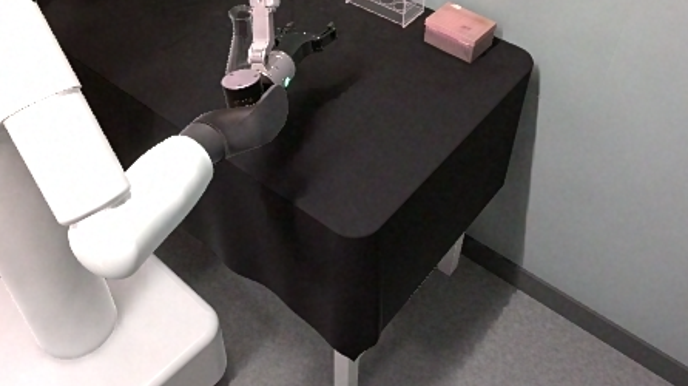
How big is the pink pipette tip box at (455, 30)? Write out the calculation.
Real size ~ 13.9 cm
Endpoints: (427, 18), (490, 45)
Size in the image = sqrt((490 - 427)**2 + (45 - 18)**2) = 69 px
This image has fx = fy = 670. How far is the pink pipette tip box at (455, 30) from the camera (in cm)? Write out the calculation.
Depth = focal length * real size / size in the image = 670 * 13.9 / 69 = 135.0 cm
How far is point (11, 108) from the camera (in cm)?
67.4
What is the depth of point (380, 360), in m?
1.663
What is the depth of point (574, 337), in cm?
169.9
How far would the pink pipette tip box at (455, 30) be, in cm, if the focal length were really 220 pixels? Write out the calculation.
Depth = focal length * real size / size in the image = 220 * 13.9 / 69 = 44.3 cm
